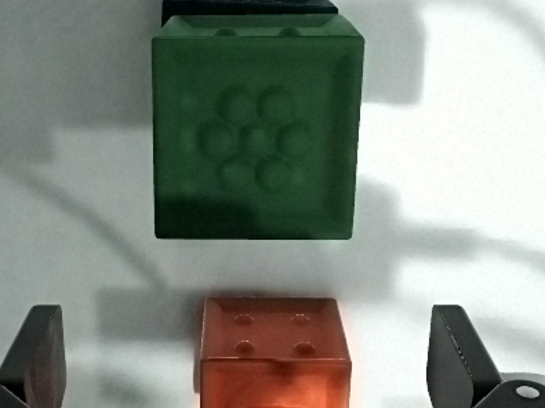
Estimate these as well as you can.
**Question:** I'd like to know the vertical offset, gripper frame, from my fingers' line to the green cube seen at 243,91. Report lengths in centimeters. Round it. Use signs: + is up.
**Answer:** +5

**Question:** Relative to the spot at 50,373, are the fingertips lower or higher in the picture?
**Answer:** Higher

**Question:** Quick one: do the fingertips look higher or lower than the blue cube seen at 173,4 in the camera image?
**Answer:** Lower

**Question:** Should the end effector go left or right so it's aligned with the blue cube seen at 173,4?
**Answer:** left

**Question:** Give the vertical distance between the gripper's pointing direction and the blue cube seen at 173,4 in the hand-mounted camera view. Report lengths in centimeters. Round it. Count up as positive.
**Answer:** +7

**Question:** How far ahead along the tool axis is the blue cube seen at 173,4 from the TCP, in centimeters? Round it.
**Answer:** 8

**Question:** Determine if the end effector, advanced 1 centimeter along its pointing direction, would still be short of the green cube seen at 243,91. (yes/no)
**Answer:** Yes

